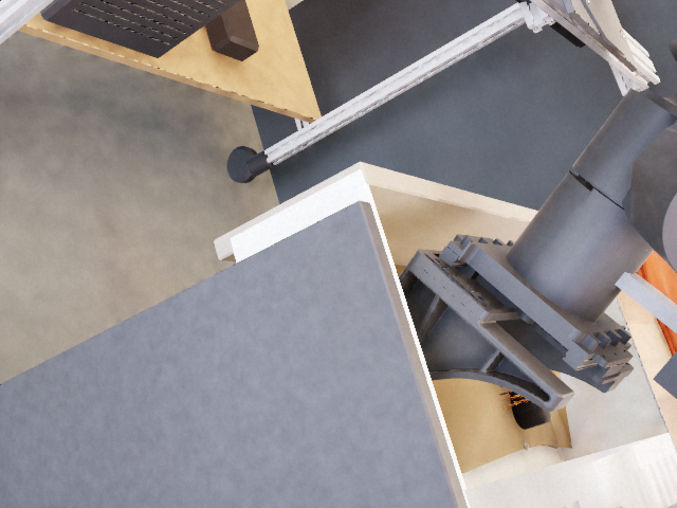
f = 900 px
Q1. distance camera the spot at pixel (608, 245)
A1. About 42.8 centimetres.

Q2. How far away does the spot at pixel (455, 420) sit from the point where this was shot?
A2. About 59.2 centimetres.

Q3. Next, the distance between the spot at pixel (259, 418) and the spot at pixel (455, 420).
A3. About 18.6 centimetres.

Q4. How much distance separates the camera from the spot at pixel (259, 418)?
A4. About 44.9 centimetres.

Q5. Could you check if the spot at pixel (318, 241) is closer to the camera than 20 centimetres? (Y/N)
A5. N.

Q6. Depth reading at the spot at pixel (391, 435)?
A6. About 40.7 centimetres.

